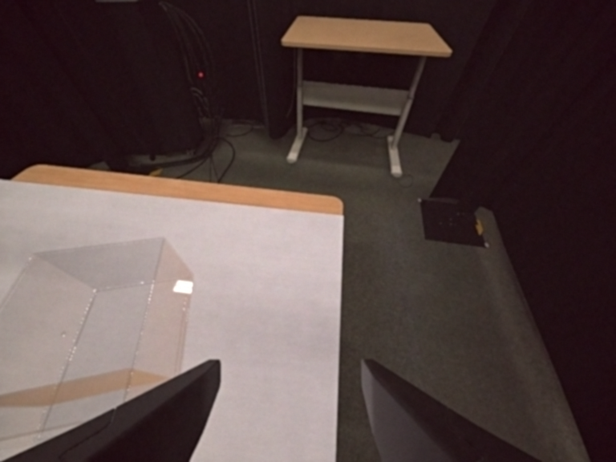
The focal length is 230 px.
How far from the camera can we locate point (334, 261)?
42.0 cm

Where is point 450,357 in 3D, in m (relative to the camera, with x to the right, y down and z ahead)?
(0.585, 0.519, 0.951)

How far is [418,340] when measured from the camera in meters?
0.988

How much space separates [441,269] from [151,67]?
1936 mm

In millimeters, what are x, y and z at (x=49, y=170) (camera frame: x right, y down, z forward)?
(-657, -154, 587)

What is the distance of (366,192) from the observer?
1.555 meters

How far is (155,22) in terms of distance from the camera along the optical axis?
123.6cm

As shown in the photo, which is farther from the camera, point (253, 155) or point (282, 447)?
point (253, 155)

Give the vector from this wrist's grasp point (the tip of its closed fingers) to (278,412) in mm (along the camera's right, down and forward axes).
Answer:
(-30, 170, 198)

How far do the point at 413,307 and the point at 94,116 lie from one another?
6.768 ft

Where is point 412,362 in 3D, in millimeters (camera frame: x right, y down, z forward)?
(424, 531, 937)

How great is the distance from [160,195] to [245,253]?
28.9 cm

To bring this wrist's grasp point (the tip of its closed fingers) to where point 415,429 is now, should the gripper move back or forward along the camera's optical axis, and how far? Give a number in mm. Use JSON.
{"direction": "back", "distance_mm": 38}

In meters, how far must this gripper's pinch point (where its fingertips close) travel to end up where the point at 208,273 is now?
0.354

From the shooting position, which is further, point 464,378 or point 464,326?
point 464,326

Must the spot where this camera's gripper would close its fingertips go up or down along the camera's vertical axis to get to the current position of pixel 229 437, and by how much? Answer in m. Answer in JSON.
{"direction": "down", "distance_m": 0.188}

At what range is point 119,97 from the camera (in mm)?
1348

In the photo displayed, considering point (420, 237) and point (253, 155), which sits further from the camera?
point (253, 155)

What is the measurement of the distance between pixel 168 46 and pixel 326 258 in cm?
168.6

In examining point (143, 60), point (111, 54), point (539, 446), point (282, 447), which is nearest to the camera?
point (282, 447)

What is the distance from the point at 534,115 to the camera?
0.991 meters

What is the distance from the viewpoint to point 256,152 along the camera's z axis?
70.94 inches

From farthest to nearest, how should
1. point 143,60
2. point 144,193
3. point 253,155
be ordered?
point 253,155, point 143,60, point 144,193

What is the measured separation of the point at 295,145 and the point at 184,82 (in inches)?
32.87

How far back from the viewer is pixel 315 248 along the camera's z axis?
437mm

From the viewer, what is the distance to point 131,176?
58.2 centimetres

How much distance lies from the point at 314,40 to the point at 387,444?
1537mm
